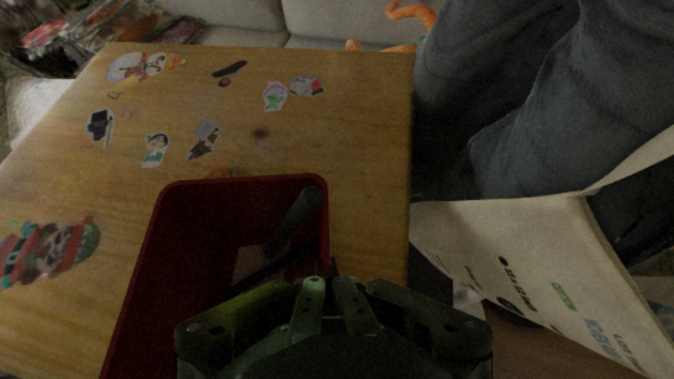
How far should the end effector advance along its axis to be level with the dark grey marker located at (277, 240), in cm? The approach depth from the fingertips to the dark grey marker located at (277, 240) is about 4 centimeters.
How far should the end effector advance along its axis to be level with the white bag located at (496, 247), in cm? The approach depth from the fingertips to the white bag located at (496, 247) is about 10 centimeters.
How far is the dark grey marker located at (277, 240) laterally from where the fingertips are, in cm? For the fingers to line up with the dark grey marker located at (277, 240), the hand should shift 4 centimeters left.
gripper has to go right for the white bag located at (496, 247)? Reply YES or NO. YES.
